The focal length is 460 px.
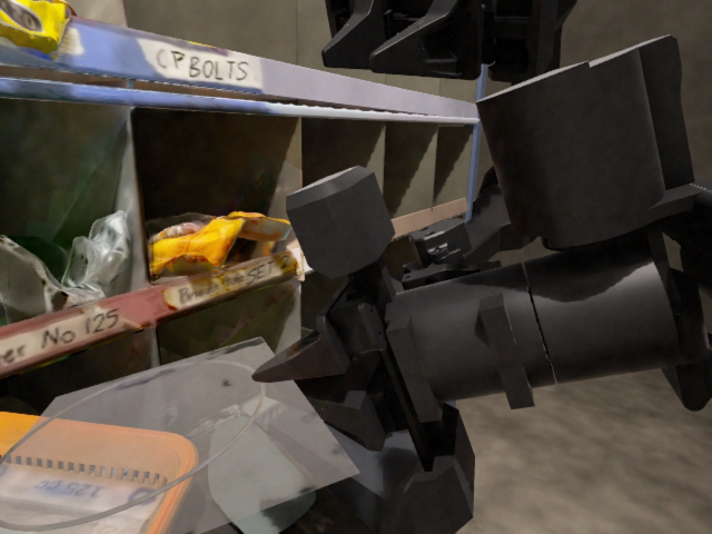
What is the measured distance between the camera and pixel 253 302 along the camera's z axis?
0.71 meters

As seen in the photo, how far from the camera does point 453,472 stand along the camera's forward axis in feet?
0.73

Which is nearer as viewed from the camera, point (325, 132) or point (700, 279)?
point (700, 279)

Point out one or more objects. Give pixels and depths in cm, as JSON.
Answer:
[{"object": "orange yellow parts bag", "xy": [194, 255], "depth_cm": 46.2}]

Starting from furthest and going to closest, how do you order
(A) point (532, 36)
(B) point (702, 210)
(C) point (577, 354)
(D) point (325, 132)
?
(D) point (325, 132)
(A) point (532, 36)
(C) point (577, 354)
(B) point (702, 210)

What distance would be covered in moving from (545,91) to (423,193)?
2.854 ft

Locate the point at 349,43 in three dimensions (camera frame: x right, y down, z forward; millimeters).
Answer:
(-4, -157, 322)

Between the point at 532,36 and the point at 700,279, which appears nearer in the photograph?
the point at 700,279

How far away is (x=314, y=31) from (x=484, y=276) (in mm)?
744

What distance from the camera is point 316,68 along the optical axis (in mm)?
821

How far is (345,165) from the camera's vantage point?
0.83m

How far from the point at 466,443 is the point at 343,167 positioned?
650 mm

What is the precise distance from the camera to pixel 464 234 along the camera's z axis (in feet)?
0.86

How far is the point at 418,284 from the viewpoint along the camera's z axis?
239mm

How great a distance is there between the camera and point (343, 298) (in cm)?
22.6

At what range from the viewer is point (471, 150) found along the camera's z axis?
1.16 metres

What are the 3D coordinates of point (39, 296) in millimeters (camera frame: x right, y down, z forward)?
(-257, 24, 372)
